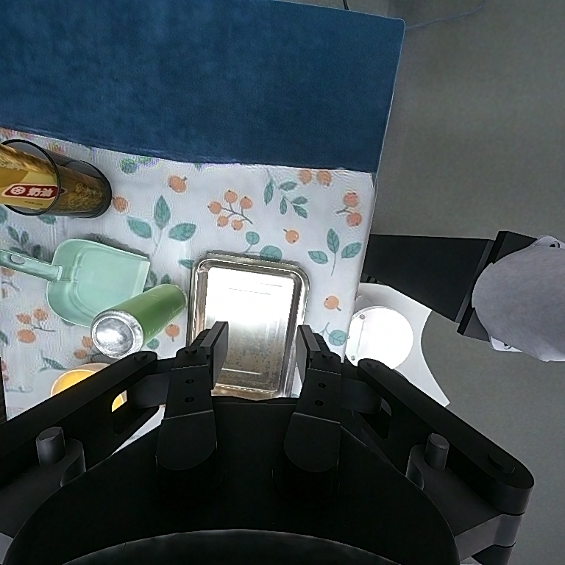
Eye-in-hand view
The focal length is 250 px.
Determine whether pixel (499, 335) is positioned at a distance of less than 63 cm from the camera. Yes
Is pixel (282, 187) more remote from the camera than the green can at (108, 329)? Yes
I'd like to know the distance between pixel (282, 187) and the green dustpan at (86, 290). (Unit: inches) Somewhere around 14.0 in.
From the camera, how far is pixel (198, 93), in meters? 0.350 m or so.
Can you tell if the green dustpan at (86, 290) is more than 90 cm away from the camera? No
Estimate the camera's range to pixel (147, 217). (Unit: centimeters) The depth is 38.4 cm.
